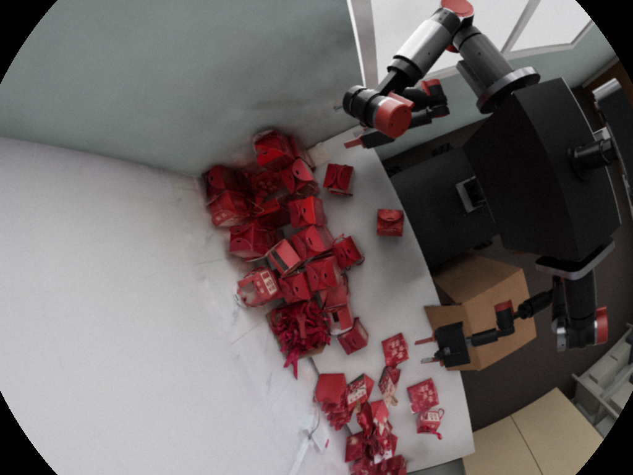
[request] How far does the dark red box at (x=295, y=172) lie from the point of view of this shot?
(1) 30.1 inches
(2) 56.4 inches
[reply] (1)
[request] How far off is the light red box at (x=280, y=254) from whoever took this picture?
(1) 9.3 inches
(2) 17.0 inches
(3) 30.9 inches
(4) 5.1 inches
[reply] (3)
[request] between the plain red bag at (x=329, y=391) and point (x=522, y=91) which is further from camera
(1) the plain red bag at (x=329, y=391)
(2) point (x=522, y=91)
[reply] (1)
